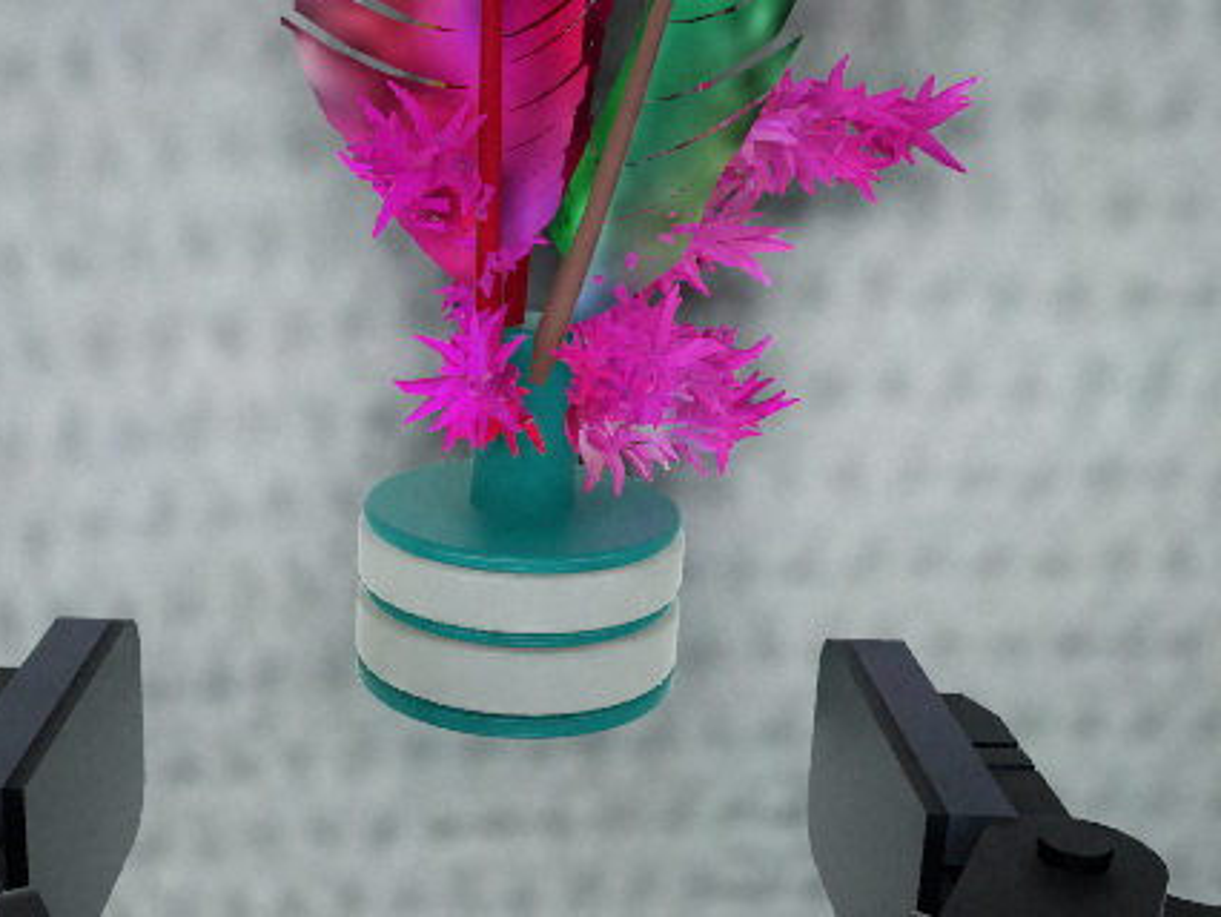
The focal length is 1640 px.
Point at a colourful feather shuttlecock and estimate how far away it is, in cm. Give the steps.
Location: (577, 565)
Opposite edges: (630, 43), (630, 721)
Span in the image = 721 - 43 = 678 px
Real span ≈ 7.2 cm
Distance from the camera = focal length × real span / span in the image = 1640 × 7.2 / 678 = 17.4 cm
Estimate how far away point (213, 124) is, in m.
0.197
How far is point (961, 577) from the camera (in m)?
0.212
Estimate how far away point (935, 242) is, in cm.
20.0
